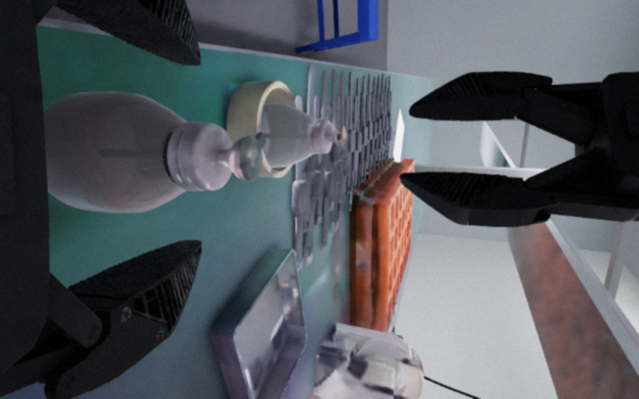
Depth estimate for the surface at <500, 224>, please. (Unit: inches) 9.5
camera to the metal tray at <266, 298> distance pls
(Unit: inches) 17.2
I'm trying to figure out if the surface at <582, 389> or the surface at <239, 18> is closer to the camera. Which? surface at <582, 389>
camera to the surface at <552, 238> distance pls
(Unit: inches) 38.1
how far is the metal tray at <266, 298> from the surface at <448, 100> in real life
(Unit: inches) 11.8
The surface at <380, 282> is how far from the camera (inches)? 32.5
